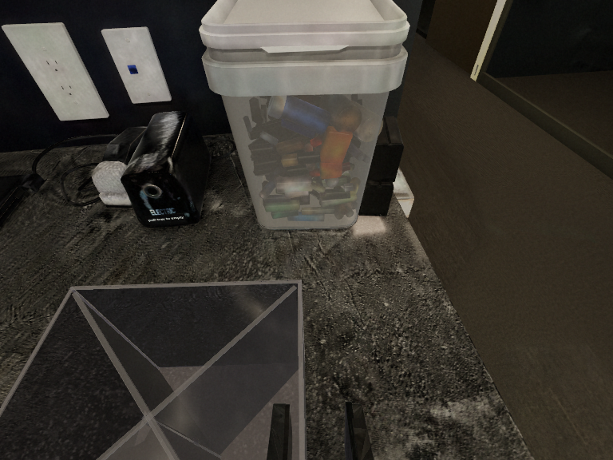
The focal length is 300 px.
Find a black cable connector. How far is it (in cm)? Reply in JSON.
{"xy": [29, 180], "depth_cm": 46.7}
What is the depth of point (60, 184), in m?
0.507
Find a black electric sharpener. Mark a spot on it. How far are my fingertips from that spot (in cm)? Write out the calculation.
Where the fingertips would meet: at (317, 423), depth ≈ 13.0 cm
Black electric sharpener: at (168, 149), depth ≈ 40.2 cm
Ahead = object depth - fingertip depth = 40.2 - 13.0 = 27.2 cm
Right of the fingertips ≈ -19.0 cm
Down from the fingertips ≈ -19.1 cm
Distance = sqrt(ahead^2 + right^2 + down^2) = sqrt(27.2^2 + (-19.0)^2 + (-19.1)^2) = 38.3 cm
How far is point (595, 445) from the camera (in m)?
0.960
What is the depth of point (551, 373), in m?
1.108
